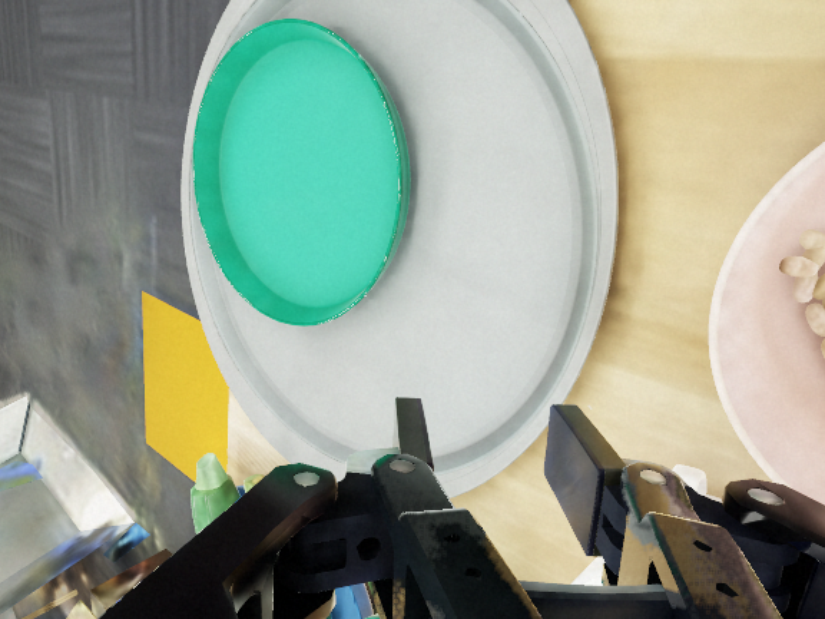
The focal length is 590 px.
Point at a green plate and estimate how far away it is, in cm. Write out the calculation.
Position in the image: (287, 106)
Edges: (290, 18), (312, 325)
Size in pixels = sqrt((312 - 290)**2 + (325 - 18)**2) = 308 px
Physical size ~ 18.4 cm
Distance = focal length * physical size / size in pixels = 590 * 18.4 / 308 = 35.2 cm
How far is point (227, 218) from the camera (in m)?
0.440
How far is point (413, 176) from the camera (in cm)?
33.0
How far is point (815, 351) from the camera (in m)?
0.219
